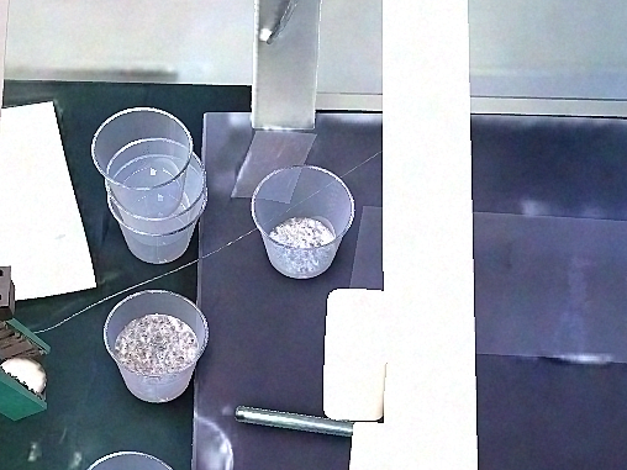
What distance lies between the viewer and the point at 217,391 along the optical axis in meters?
2.160

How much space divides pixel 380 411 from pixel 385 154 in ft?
0.461

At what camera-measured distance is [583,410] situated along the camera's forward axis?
7.088 feet

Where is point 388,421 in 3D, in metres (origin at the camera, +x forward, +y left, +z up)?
(1.731, -0.037, -0.092)

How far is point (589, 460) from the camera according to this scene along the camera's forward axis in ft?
7.022

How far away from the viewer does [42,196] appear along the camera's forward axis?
7.434ft

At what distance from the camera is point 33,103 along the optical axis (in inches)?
91.03

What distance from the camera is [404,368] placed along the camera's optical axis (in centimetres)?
169.6

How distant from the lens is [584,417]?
215.8cm

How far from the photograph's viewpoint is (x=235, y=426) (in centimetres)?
214.6

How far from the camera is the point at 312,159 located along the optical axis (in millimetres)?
2261

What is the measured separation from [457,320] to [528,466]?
1.442ft

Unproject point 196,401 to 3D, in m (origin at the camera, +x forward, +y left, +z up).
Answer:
(2.156, 0.072, -0.102)

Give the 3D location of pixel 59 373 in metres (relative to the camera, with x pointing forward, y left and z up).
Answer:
(2.194, 0.159, -0.087)
